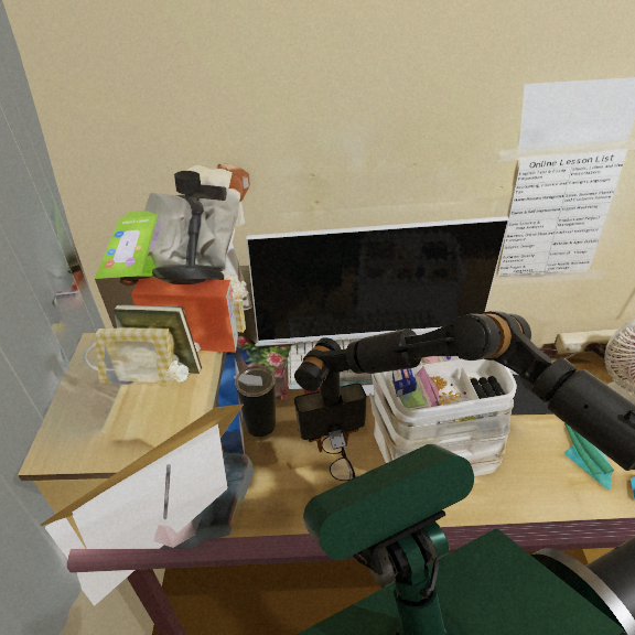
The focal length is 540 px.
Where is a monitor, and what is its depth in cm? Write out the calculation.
Position in the image: (355, 275)
Opposite edges: (252, 291), (494, 273)
Apparent size = sqrt((494 - 252)^2 + (291 - 273)^2) = 243 px
Physical size: about 52.7 cm
Depth = focal length * physical size / apparent size = 540 * 52.7 / 243 = 117.1 cm
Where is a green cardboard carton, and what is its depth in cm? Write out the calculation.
Position in the image: (129, 262)
Opposite edges: (118, 276), (136, 210)
Apparent size = sqrt((136 - 118)^2 + (276 - 210)^2) = 68 px
Physical size: about 14.0 cm
Depth = focal length * physical size / apparent size = 540 * 14.0 / 68 = 111.2 cm
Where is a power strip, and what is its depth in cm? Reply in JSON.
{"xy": [592, 345], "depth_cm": 140.3}
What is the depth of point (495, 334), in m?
0.751
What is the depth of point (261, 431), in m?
1.310
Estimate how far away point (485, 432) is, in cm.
111.1
